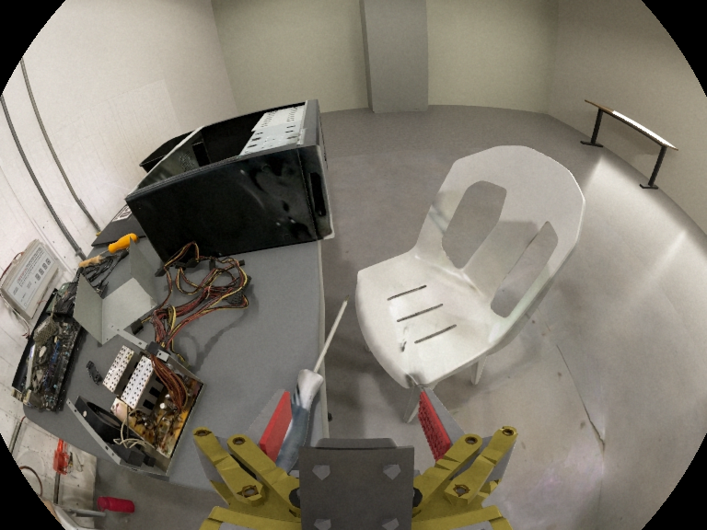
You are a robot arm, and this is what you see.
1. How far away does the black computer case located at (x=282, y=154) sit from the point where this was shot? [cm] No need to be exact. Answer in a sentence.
I'd estimate 35 cm.
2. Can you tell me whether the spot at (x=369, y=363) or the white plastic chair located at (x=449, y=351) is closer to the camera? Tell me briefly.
The white plastic chair located at (x=449, y=351), it seems.
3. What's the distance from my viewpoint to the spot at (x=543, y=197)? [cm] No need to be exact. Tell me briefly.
Estimated at 53 cm.
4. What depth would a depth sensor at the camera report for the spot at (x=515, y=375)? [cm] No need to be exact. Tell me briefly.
Somewhere near 91 cm.
